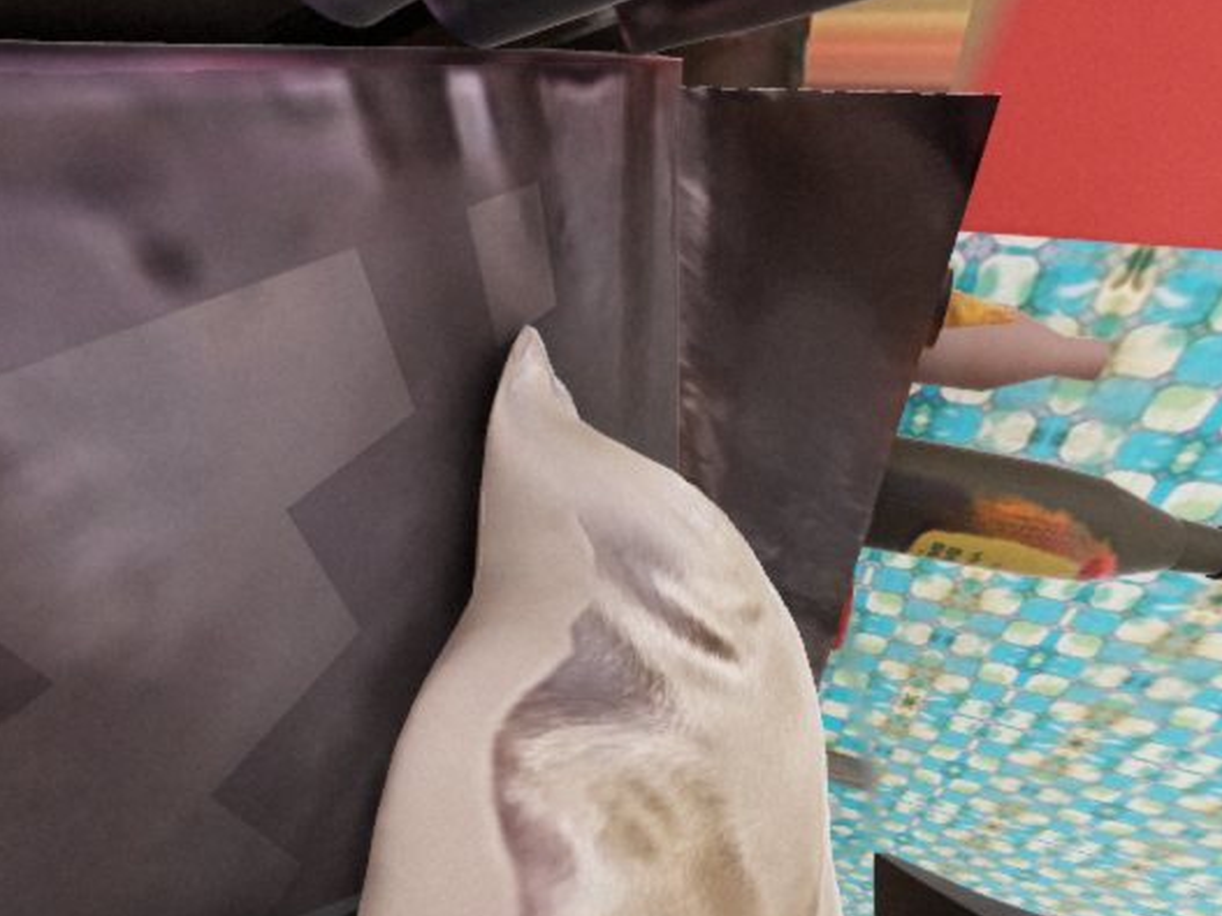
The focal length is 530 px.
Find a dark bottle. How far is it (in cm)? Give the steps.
Position in the image: (956, 515)
Edge pixels: (1042, 577), (1062, 466)
Apparent span = sqrt((1062 - 1042)^2 + (577 - 466)^2) = 113 px
True span ≈ 7.0 cm
Depth = focal length * true span / apparent span = 530 * 7.0 / 113 = 32.8 cm
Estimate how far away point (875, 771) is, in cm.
83.7
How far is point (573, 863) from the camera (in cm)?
8.6
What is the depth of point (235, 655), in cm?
8.2
